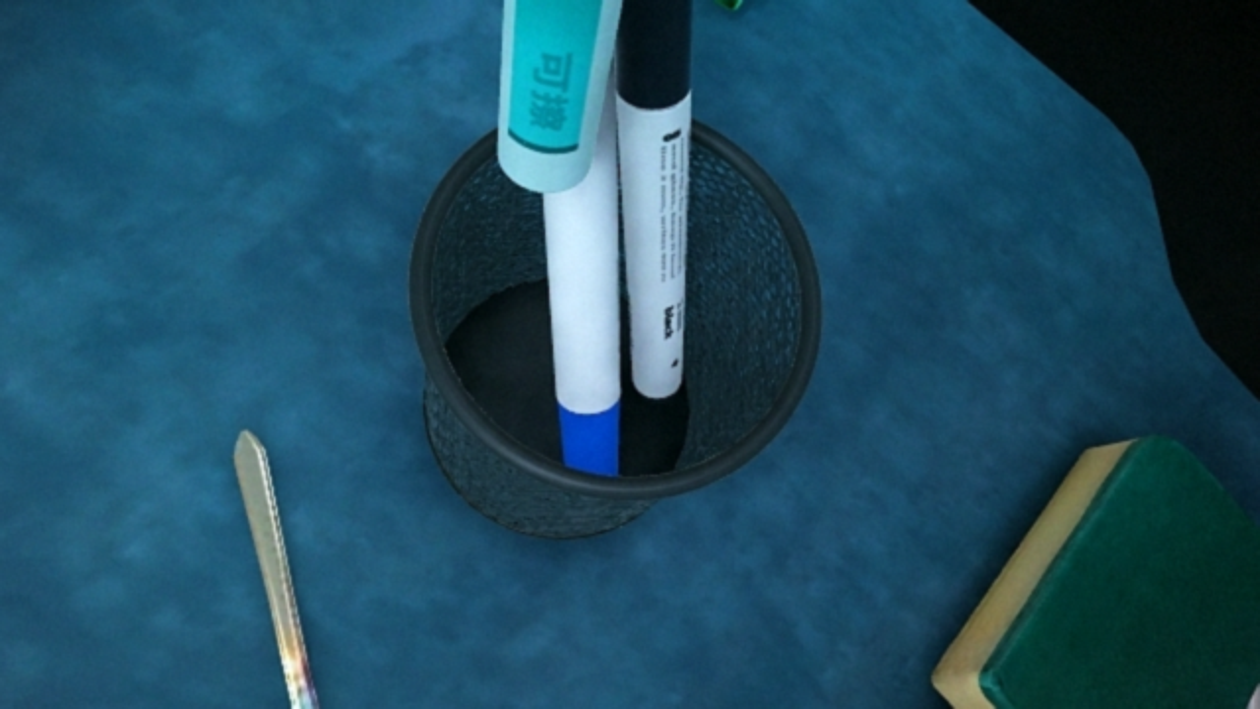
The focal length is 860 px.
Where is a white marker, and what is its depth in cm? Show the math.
Pixel: (656, 223)
Edges: (624, 247), (687, 247)
Size in pixels = 687 - 624 = 63 px
True size ≈ 1.5 cm
Distance = focal length · true size / size in pixels = 860 · 1.5 / 63 = 20.5 cm
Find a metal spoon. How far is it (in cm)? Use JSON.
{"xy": [300, 690], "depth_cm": 22.4}
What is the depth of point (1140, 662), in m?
0.248
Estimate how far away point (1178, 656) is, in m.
0.252
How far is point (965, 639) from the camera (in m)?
0.263
